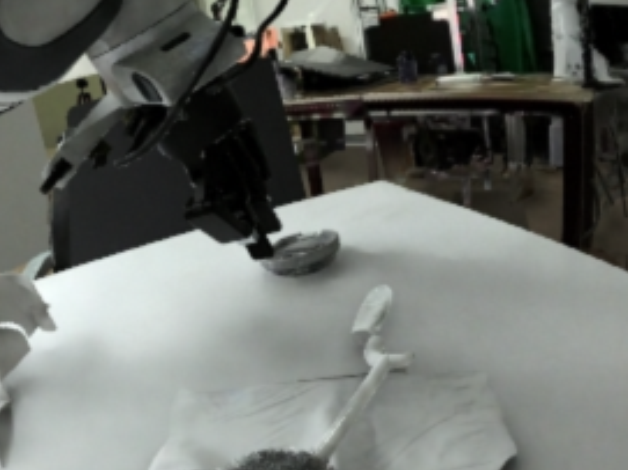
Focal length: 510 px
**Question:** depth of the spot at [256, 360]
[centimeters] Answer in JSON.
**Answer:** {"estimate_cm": 37.4}

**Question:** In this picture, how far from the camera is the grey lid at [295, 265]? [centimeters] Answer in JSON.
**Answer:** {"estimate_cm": 49.5}

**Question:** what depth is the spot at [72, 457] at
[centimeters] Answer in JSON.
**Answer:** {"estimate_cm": 28.3}

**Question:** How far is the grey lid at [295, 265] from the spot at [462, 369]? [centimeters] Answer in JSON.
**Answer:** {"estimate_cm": 21.2}

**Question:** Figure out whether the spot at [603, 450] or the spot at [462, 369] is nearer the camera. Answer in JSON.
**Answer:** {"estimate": "spot at [603, 450]"}

